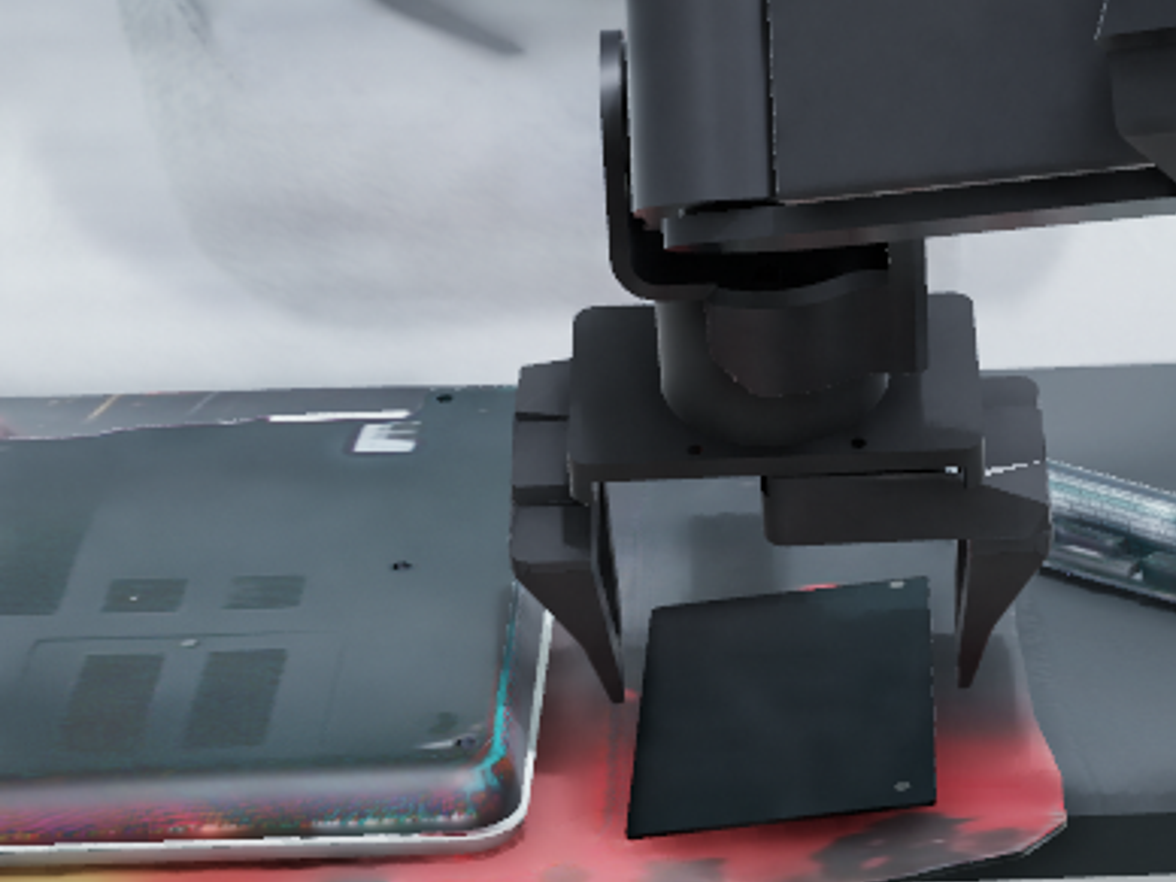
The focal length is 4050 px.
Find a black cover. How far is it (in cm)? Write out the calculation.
Pixel: (747, 707)
Edge pixels: (636, 724), (932, 690)
Size in pixels = sqrt((932 - 636)^2 + (724 - 690)^2) = 298 px
Real size ≈ 7.9 cm
Distance = focal length * real size / size in pixels = 4050 * 7.9 / 298 = 107.4 cm
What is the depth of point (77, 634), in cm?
107.9
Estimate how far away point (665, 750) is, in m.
1.055
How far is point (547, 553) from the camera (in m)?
1.002
